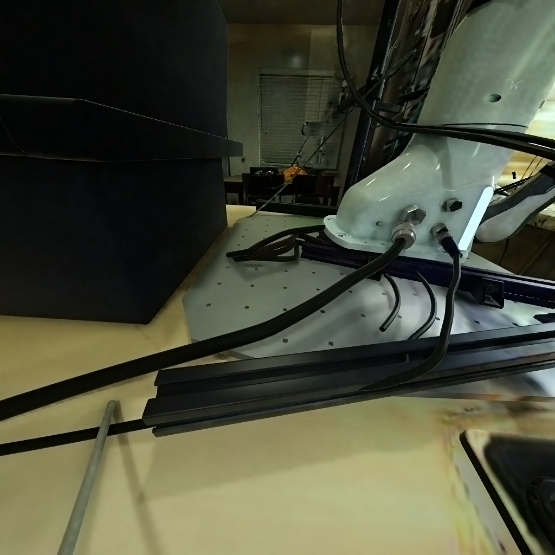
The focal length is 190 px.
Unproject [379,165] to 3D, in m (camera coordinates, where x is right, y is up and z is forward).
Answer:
(0.561, 0.618, 1.052)

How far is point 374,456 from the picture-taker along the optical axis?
111mm

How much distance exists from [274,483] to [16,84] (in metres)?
0.23

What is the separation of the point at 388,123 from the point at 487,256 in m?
0.66

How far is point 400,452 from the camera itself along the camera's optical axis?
113 mm

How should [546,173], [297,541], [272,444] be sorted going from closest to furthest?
[297,541], [272,444], [546,173]

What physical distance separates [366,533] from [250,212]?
561 millimetres

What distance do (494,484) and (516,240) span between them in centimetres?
77.5

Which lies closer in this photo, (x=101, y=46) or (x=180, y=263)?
(x=101, y=46)

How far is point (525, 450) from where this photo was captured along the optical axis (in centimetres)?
11.1

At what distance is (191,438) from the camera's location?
11.4 centimetres

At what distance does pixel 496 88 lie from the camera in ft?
0.61

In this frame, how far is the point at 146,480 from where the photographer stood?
98 millimetres

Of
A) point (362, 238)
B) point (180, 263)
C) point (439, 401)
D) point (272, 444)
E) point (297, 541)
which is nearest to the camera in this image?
point (297, 541)

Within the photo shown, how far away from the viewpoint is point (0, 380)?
0.14 metres

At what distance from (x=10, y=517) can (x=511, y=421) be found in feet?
0.93

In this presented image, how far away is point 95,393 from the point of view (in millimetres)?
131

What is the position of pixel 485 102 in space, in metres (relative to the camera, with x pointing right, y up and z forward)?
(0.210, 0.176, 0.192)

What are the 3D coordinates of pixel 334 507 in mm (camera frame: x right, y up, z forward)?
(28, -113, 94)

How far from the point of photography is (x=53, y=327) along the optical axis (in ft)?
0.58

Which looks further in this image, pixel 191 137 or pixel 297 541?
pixel 191 137

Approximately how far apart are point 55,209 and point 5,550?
6.57 inches

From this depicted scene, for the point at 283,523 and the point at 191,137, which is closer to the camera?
the point at 283,523
